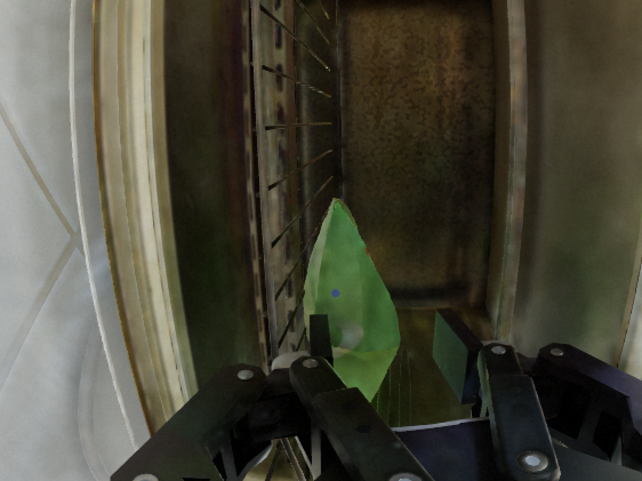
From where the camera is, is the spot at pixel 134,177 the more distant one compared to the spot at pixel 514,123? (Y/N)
N.
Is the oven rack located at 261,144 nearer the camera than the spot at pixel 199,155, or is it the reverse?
The oven rack located at 261,144.
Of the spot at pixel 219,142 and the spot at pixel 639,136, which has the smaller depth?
The spot at pixel 639,136.
